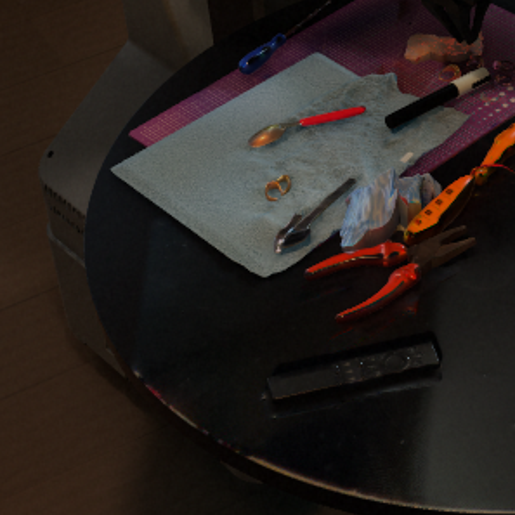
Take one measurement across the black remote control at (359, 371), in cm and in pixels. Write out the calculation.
Real span: about 16.1 cm
Edges: (270, 391), (436, 354)
Span in pixels = sqrt((436 - 270)^2 + (391 - 354)^2) = 170 px
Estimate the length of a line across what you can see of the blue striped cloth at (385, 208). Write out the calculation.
Real span: about 5.9 cm
Edges: (371, 182), (398, 230)
Span in pixels = sqrt((398 - 371)^2 + (230 - 182)^2) = 55 px
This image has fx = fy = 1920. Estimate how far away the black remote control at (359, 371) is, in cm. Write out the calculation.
Distance from the camera = focal length * real span / span in pixels = 1920 * 16.1 / 170 = 181.8 cm
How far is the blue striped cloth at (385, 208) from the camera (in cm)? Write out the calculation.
Distance from the camera = focal length * real span / span in pixels = 1920 * 5.9 / 55 = 206.0 cm
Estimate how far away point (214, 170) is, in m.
2.07
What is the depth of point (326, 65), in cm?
220.9
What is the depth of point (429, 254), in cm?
192.3
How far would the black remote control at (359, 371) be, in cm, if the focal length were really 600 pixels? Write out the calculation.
Distance from the camera = focal length * real span / span in pixels = 600 * 16.1 / 170 = 56.8 cm
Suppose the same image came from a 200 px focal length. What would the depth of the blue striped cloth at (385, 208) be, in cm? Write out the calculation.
Distance from the camera = focal length * real span / span in pixels = 200 * 5.9 / 55 = 21.5 cm
